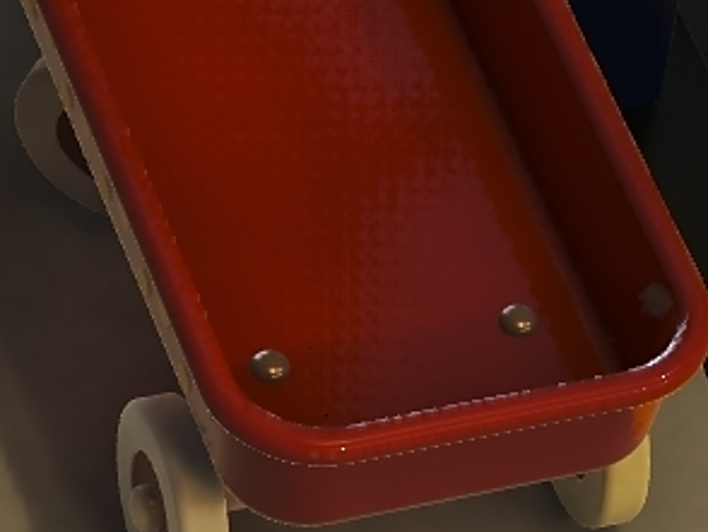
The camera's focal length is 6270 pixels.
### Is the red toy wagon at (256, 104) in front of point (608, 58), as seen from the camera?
Yes.

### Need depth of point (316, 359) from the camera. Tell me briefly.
Maybe 59 centimeters.

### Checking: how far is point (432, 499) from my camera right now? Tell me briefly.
Estimated at 58 centimeters.

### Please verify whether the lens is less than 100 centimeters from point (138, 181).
Yes.

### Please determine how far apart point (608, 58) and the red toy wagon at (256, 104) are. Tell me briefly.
Somewhere around 89 centimeters.

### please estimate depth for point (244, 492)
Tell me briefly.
Somewhere near 58 centimeters.

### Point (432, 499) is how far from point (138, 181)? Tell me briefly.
Estimated: 4 centimeters.

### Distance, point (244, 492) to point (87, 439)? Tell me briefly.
My estimate is 4 centimeters.

